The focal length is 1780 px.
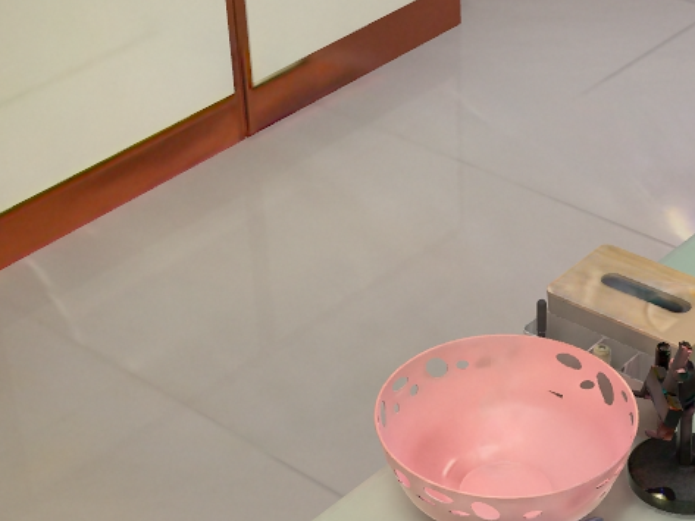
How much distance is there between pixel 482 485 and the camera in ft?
5.979

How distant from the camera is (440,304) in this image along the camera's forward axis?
2.807 meters

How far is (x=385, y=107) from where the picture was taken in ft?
11.028

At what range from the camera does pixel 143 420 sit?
2.597 metres

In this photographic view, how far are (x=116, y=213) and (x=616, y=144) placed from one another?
90.0cm

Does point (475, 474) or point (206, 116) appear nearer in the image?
point (475, 474)

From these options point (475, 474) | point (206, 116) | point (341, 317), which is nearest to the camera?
point (475, 474)

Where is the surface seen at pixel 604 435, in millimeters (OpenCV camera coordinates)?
(262, 178, 1816)

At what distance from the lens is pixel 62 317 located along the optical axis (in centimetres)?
283.0

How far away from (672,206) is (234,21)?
83.5 centimetres

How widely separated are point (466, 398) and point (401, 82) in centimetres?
164.0

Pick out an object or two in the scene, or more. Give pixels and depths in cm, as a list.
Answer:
- pink perforated bowl (517, 445): 186.0 cm

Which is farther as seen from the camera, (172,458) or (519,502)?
(172,458)

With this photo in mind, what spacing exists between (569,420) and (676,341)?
0.455 ft

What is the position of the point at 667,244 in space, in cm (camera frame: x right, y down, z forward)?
(52.5, -2.6, 291.8)

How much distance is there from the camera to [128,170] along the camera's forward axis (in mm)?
3092

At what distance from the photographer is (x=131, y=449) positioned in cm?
254.1

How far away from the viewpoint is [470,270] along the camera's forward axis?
113.49 inches
